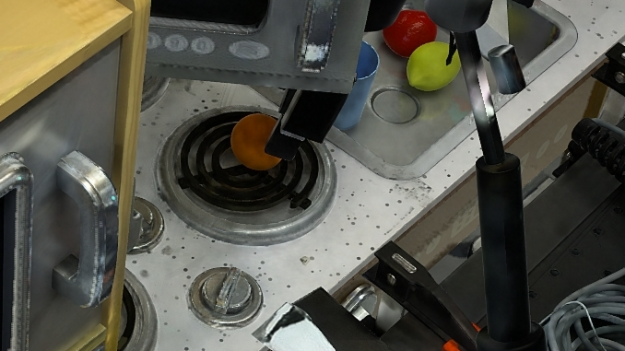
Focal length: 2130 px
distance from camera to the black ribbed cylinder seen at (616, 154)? 1.40 m.
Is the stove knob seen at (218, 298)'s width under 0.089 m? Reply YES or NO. YES.
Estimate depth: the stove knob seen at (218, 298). 1.49 m.
